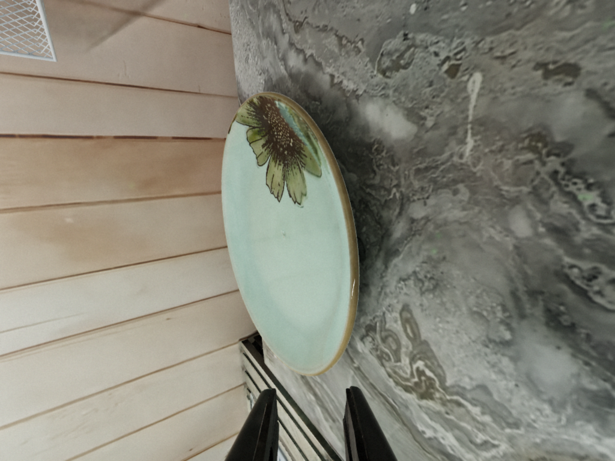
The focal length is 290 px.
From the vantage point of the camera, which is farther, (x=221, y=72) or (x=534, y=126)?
(x=221, y=72)

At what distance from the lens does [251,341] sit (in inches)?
16.78

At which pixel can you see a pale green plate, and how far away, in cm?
(281, 182), 21.5 cm

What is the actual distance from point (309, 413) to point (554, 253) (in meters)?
0.246

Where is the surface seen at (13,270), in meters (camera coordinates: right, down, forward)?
(-0.281, 0.038, 0.276)

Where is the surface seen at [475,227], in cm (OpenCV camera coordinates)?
(6.4, -0.1, 10.9)

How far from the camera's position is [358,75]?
147 millimetres

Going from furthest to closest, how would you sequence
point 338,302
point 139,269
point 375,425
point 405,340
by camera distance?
point 139,269
point 338,302
point 405,340
point 375,425

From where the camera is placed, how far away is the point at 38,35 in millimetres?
259

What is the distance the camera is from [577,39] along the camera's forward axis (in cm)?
7.9

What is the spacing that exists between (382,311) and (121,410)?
0.366m

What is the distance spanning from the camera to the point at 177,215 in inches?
13.61

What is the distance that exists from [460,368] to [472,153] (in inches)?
3.53

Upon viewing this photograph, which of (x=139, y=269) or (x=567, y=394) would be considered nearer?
(x=567, y=394)

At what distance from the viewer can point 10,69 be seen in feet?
0.831

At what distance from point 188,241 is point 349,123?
0.272 metres

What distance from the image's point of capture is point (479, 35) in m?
0.098

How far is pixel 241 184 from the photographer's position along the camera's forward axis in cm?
27.3
